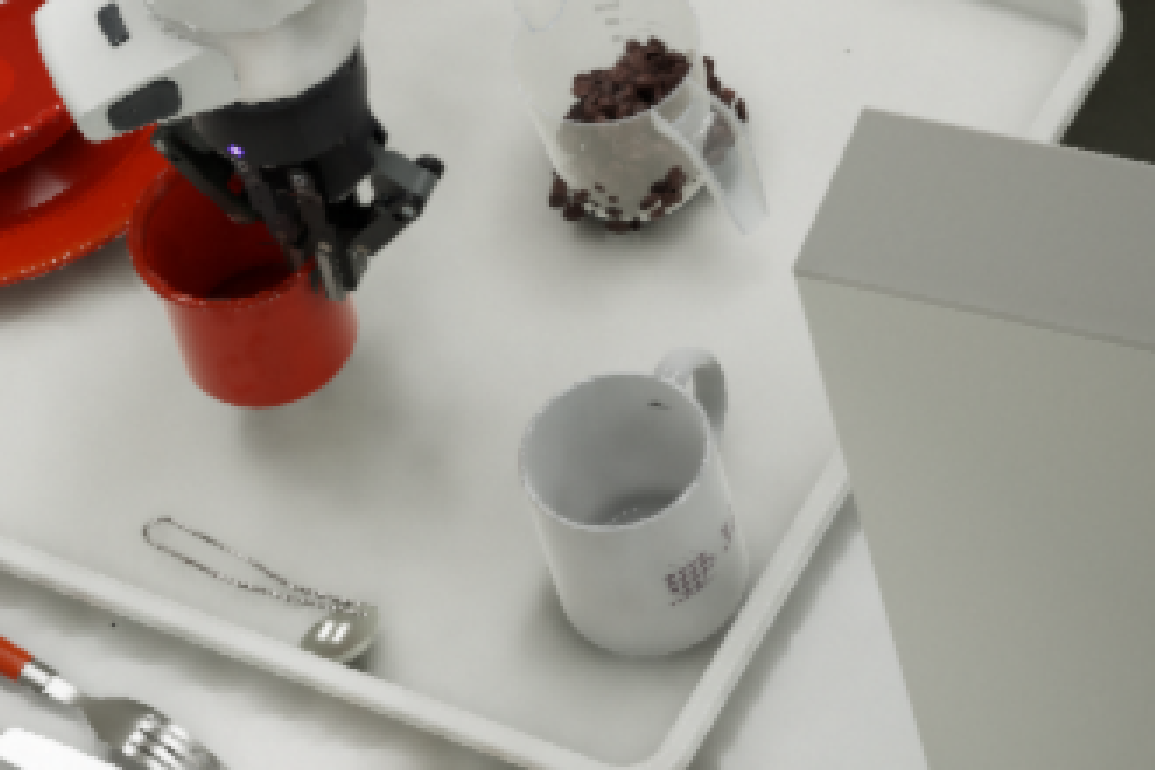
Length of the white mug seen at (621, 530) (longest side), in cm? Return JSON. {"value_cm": 12}
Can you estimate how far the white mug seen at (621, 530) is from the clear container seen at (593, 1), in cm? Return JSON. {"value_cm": 30}
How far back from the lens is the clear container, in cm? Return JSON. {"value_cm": 361}
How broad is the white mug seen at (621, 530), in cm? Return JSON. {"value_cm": 8}
